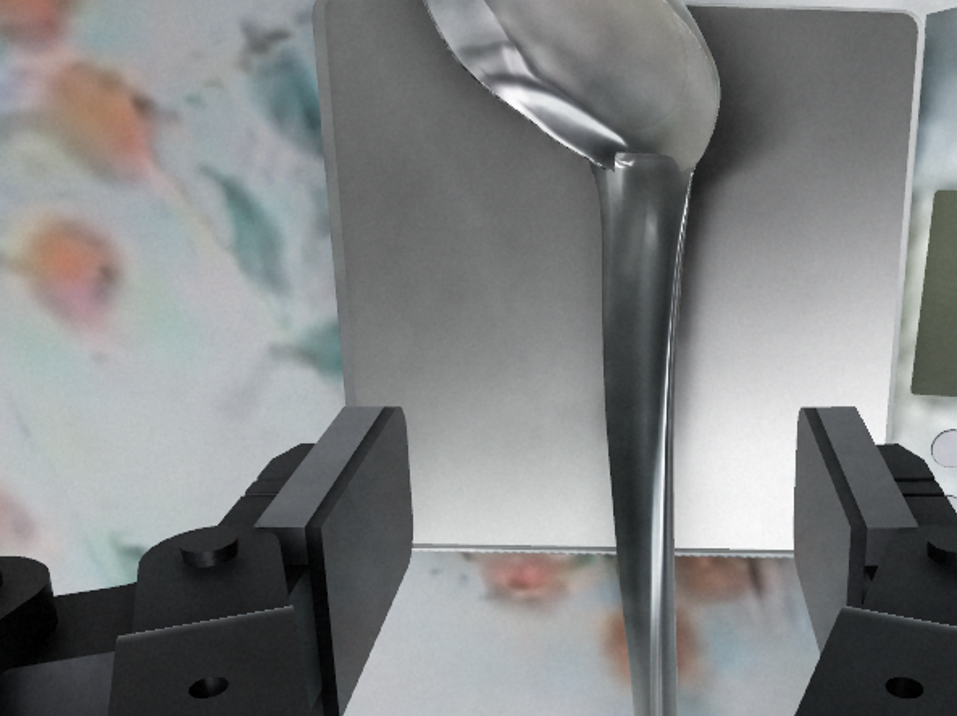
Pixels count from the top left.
Estimate the straight-line distance from the gripper tips to the silver spoon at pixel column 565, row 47. (in centimetres) Answer: Something like 7.0 cm.
Tell me which is closer to the gripper: pixel column 633, row 181 or pixel column 347, row 73. Answer: Pixel column 633, row 181.
How far does the hand need to go straight ahead to be even with pixel column 749, row 207? (in centimetres) Answer: 5.8 cm.
Across and up/down, how far is pixel column 749, row 207 from where the TCP is pointing? (in centimetres) Answer: The move is 2.3 cm right and 2.5 cm up.
